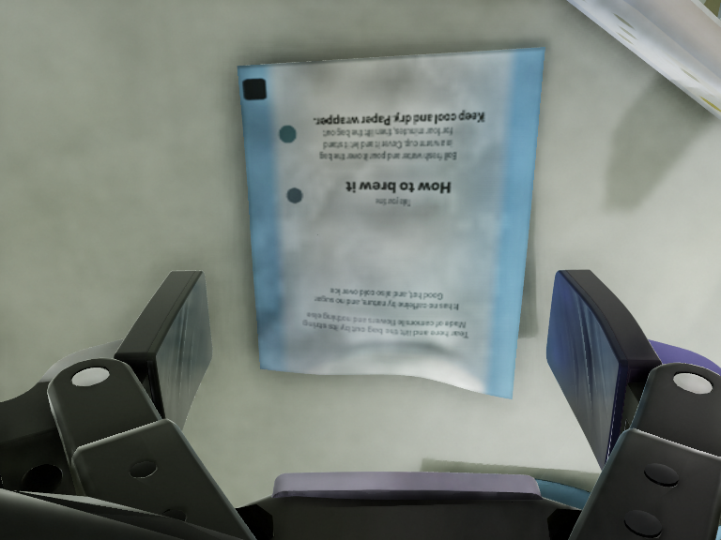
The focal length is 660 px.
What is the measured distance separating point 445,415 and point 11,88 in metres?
0.134

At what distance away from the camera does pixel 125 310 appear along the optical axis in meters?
0.167

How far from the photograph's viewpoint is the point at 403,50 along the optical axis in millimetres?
142

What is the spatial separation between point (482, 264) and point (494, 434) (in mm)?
54

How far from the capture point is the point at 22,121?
14.8cm

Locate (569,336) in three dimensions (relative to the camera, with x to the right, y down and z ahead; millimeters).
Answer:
(42, 13, 131)

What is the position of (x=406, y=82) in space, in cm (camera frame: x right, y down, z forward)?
(1.0, -4.1, 14.2)

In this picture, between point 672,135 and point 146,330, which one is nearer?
point 146,330

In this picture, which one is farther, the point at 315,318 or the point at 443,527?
the point at 315,318

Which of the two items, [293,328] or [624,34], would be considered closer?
[624,34]

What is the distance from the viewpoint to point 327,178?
0.149m

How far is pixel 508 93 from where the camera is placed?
0.144 metres

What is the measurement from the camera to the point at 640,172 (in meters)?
0.153

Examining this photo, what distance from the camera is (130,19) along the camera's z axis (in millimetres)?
139

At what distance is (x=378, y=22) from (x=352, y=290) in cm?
6.1

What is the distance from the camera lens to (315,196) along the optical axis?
15.0 centimetres

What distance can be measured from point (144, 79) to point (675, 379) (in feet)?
0.395
